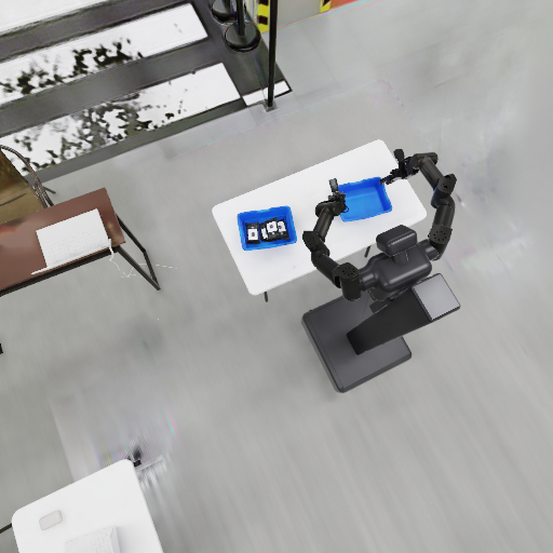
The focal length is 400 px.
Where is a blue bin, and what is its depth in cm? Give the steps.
Position in the image: (255, 217)
Edges: (239, 232), (293, 223)
Apparent span = √((293 − 239)² + (232 − 223)²) = 55 px
Physical span ≈ 31.5 cm
Distance = focal length × physical span / apparent span = 400 × 31.5 / 55 = 229.1 cm
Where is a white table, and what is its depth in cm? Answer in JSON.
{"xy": [104, 491], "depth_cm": 194.9}
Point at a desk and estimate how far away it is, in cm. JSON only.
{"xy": [22, 237], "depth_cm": 204.6}
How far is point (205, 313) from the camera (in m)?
2.96
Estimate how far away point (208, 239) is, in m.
3.12
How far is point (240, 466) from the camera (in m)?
2.69
